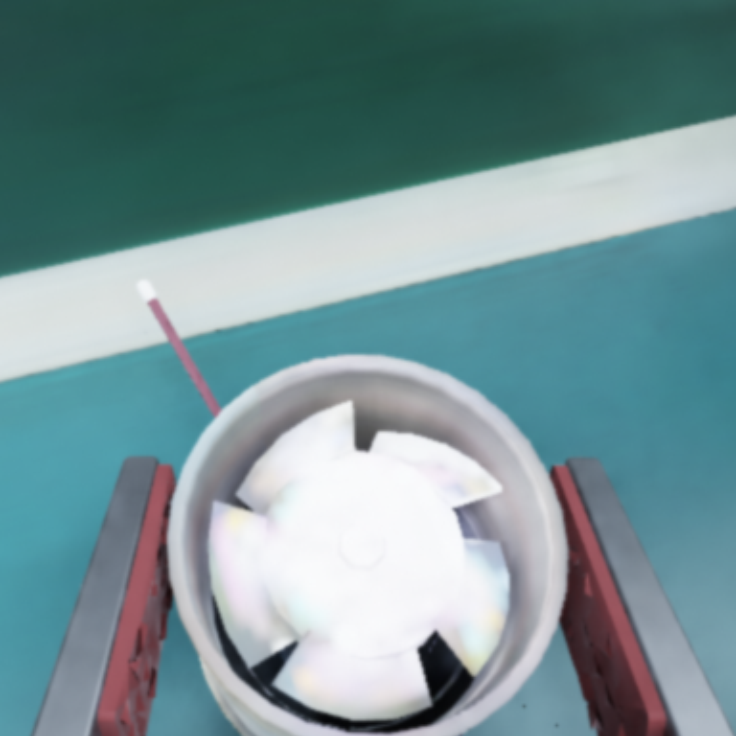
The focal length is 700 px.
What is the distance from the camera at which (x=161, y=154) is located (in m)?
0.233

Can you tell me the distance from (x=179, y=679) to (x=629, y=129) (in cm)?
22.5

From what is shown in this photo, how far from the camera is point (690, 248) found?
0.744 ft

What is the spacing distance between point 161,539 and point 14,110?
0.668ft

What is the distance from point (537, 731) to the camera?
16.0 centimetres

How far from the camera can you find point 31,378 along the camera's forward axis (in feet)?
0.620

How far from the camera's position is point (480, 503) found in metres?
0.132

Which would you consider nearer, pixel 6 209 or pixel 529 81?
pixel 6 209

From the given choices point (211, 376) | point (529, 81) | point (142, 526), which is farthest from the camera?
point (529, 81)

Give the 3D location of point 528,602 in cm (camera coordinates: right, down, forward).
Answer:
(2.4, 3.6, 11.0)

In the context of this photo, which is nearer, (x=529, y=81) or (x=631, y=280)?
(x=631, y=280)

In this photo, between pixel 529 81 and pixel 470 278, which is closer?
pixel 470 278

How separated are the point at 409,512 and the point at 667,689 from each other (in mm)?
43

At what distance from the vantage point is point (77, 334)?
19.5cm

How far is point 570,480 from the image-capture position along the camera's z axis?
11.0 cm

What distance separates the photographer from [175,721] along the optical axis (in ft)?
0.507

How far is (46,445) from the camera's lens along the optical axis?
0.181m

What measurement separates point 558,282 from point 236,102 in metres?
0.128

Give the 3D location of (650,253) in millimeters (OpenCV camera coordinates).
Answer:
(87, -36, 225)

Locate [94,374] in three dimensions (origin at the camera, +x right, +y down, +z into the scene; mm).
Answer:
(-77, 2, 191)

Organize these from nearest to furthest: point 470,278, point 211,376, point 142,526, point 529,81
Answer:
point 142,526 → point 211,376 → point 470,278 → point 529,81

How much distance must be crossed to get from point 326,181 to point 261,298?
0.052m

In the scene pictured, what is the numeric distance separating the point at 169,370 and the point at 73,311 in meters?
0.035
